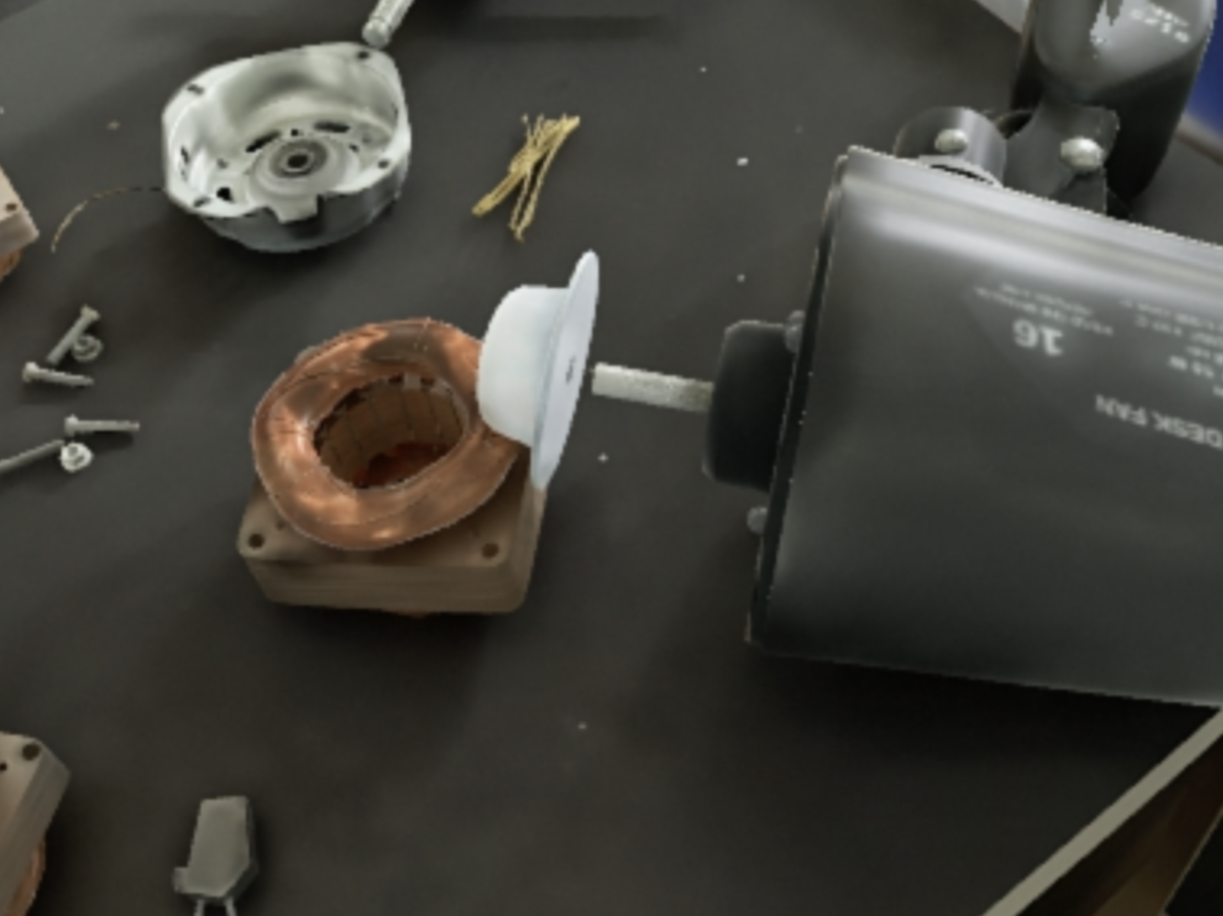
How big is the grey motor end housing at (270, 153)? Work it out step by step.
Physical size ≈ 8.4 cm
Endpoints: (165, 171), (407, 131)
Size in pixels = sqrt((407 - 165)^2 + (171 - 131)^2) = 245 px
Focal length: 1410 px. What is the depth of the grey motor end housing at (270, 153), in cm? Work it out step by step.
Distance = focal length * physical size / size in pixels = 1410 * 8.4 / 245 = 48.3 cm
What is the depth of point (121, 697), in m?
0.40
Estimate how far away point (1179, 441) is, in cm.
31.5
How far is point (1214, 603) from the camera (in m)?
0.31
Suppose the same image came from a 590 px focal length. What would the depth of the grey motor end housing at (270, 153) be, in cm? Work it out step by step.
Distance = focal length * physical size / size in pixels = 590 * 8.4 / 245 = 20.2 cm
